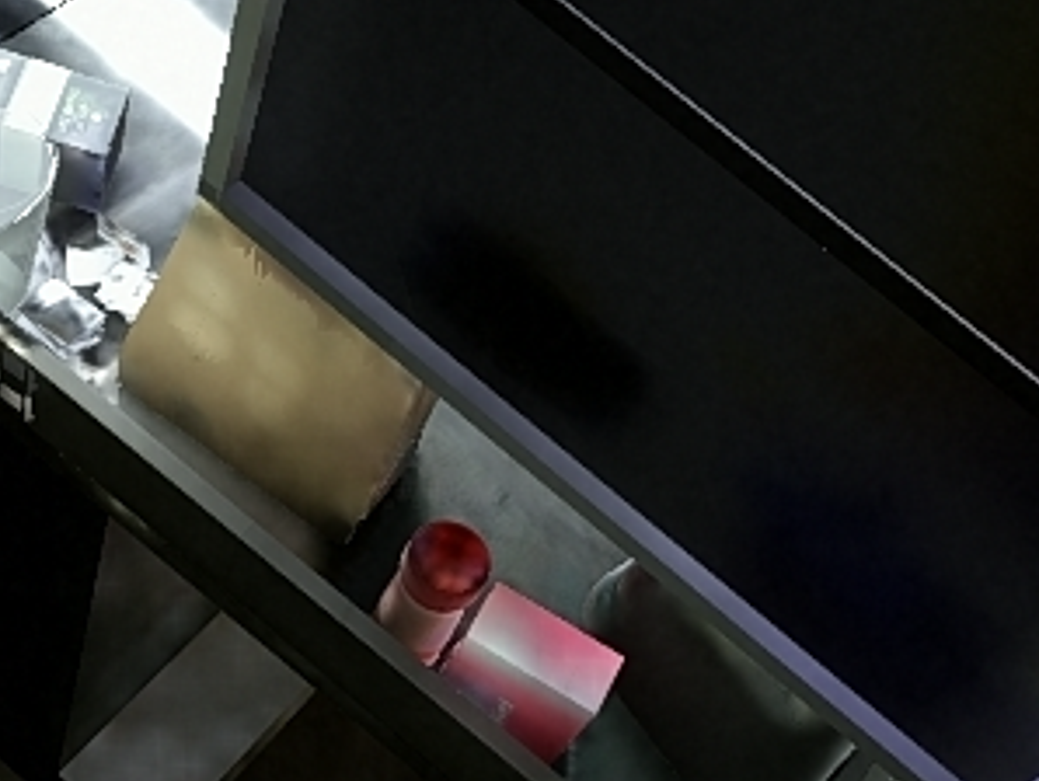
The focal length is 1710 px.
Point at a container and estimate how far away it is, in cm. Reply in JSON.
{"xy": [430, 590], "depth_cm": 135.7}
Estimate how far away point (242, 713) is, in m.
2.220
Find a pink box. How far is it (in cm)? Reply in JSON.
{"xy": [559, 671], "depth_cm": 135.3}
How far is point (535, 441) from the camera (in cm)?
107.8
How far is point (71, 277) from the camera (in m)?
1.590
